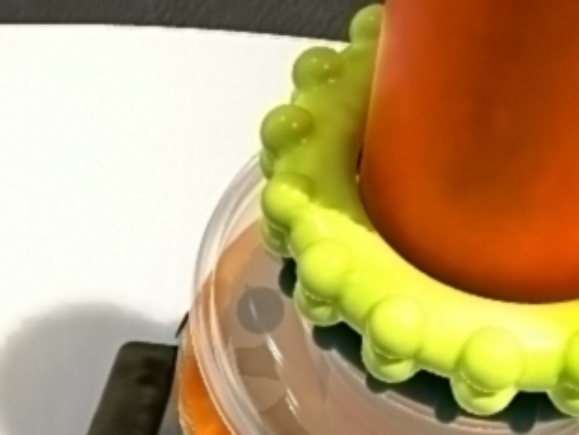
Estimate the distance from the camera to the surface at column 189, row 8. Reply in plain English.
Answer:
Estimated at 198 centimetres.
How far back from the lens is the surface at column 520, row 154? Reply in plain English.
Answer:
Close to 15 centimetres.
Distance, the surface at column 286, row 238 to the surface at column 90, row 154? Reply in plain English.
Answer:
It comes to 17 centimetres.
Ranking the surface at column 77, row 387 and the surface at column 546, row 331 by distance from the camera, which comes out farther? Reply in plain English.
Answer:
The surface at column 77, row 387, by depth.
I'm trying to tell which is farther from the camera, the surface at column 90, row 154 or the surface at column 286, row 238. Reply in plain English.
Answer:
The surface at column 90, row 154 is further.
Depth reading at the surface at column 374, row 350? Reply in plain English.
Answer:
Depth: 17 centimetres.
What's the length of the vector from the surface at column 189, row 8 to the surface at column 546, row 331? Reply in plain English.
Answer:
It comes to 186 centimetres.
